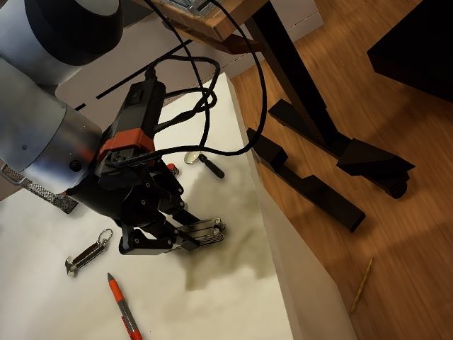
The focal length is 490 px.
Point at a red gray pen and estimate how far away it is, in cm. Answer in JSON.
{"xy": [119, 297], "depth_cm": 62.4}
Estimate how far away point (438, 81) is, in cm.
136.0
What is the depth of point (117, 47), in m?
2.054
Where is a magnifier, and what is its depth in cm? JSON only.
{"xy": [194, 159], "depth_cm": 73.7}
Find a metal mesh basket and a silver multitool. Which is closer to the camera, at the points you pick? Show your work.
Metal mesh basket: at (66, 207), depth ≈ 84.1 cm
Silver multitool: at (199, 229), depth ≈ 62.0 cm
Depths: 62.0 < 84.1
Answer: silver multitool
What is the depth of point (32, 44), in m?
0.469
